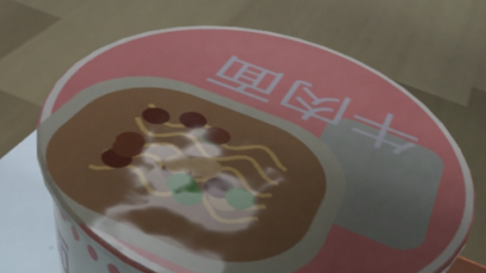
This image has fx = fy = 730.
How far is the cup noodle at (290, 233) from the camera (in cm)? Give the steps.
Physical span ≈ 11.0 cm
Edge pixels: (56, 233), (469, 233)
Apparent span = 469 − 56 = 413 px
Depth = focal length × physical span ÷ apparent span = 730 × 11.0 ÷ 413 = 19.4 cm
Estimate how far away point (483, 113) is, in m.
0.689
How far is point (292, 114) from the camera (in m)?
0.228
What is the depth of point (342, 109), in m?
0.236
